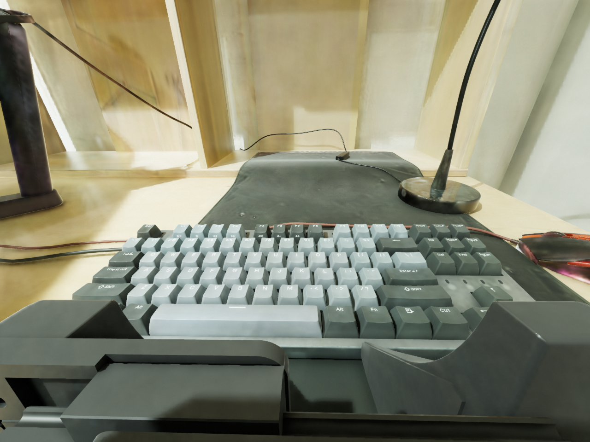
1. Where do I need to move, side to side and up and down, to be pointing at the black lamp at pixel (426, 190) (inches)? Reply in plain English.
Translate 7.9 in right and 1.7 in up.
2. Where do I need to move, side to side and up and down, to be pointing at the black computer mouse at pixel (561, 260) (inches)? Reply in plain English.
Translate 9.9 in right and 0.5 in up.
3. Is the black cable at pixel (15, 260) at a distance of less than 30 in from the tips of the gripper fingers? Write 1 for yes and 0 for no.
1
